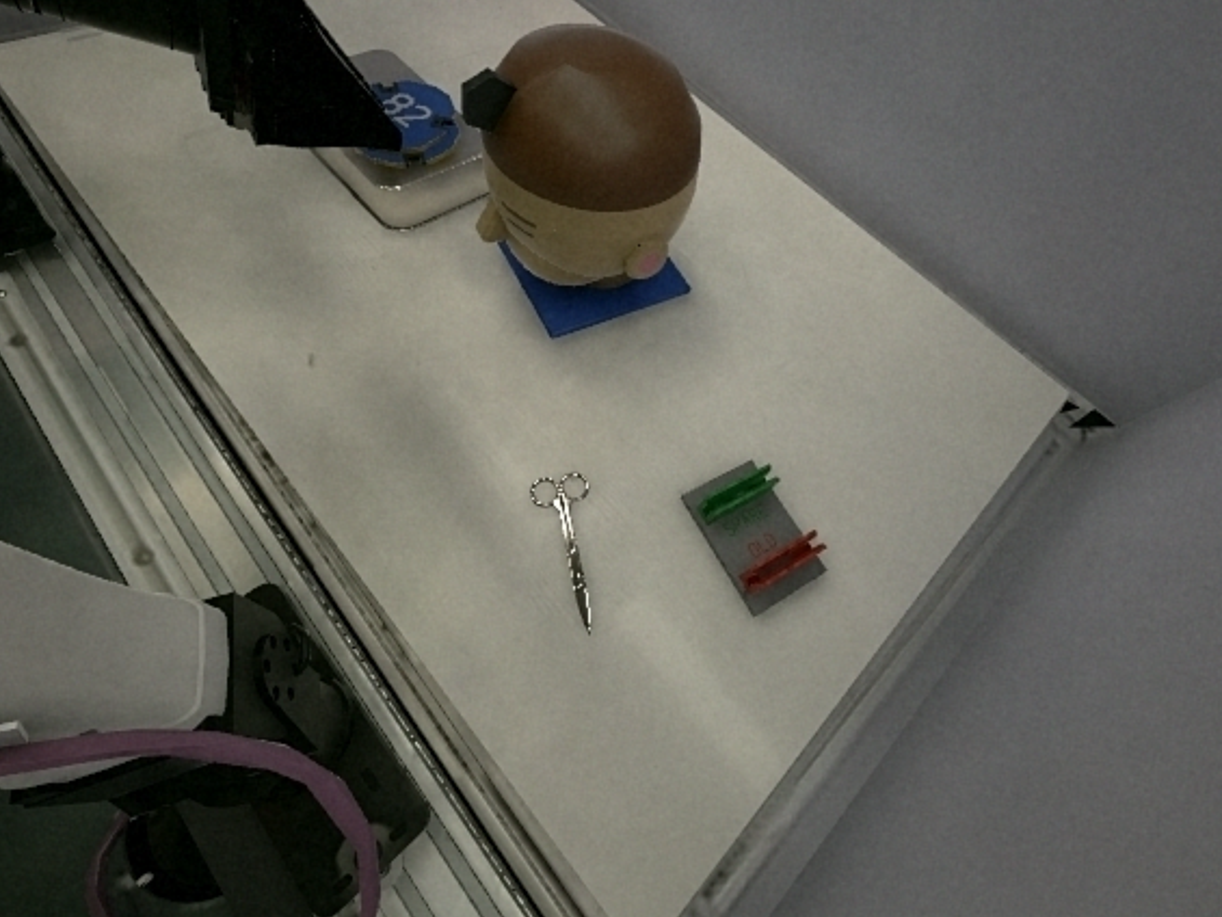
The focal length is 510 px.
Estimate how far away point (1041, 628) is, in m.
0.39
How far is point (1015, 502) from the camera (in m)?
0.53
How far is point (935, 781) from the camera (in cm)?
33.6
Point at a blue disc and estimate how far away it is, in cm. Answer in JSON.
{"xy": [442, 152], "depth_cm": 53.9}
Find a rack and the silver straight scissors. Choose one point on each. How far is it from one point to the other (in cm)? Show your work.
Rack: pixel (753, 524), depth ~ 45.4 cm
Silver straight scissors: pixel (585, 604), depth ~ 40.9 cm
Difference across the image ~ 15.7 cm
Depth difference = 45.4 - 40.9 = 4.5 cm
Straight-line distance = sqrt(difference across the image**2 + depth difference**2) = sqrt(15.7**2 + 4.5**2) = 16.3 cm
